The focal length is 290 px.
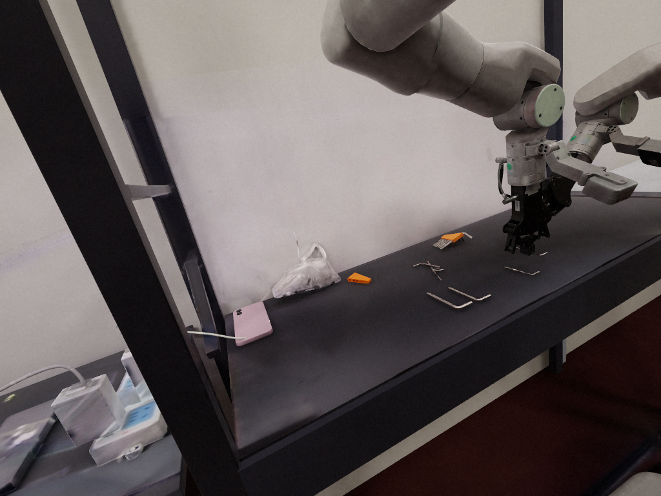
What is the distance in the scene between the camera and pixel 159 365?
0.263 m

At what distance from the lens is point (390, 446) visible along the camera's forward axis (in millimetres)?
390

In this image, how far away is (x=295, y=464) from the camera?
0.337m

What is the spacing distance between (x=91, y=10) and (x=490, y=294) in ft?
2.698

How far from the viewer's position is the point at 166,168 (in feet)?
1.840

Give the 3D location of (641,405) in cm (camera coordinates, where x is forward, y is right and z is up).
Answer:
(100.8, 106.6, -53.9)

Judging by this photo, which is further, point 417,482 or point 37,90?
point 417,482

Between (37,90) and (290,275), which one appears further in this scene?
(290,275)

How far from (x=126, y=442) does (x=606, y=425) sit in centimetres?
135.8

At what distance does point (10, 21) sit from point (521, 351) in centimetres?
65.3

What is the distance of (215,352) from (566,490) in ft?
3.446

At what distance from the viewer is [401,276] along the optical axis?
0.668 meters

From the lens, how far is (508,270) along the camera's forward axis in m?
0.581

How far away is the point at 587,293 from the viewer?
0.503 metres

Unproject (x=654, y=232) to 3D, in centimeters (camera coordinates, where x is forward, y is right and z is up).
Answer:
(59.5, 65.5, 3.1)

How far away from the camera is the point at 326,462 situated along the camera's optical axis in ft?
1.161

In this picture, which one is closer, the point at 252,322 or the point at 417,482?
the point at 252,322
